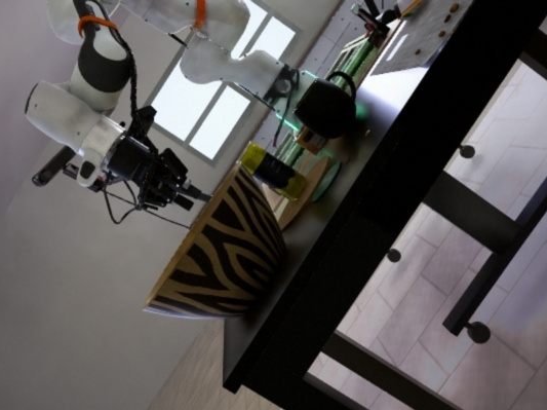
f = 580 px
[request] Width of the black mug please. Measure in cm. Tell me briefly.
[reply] Somewhere near 11.1 centimetres.
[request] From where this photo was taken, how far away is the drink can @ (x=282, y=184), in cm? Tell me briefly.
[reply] Somewhere near 115.4 centimetres.
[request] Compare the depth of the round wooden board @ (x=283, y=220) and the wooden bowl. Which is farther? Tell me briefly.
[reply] I think the round wooden board.
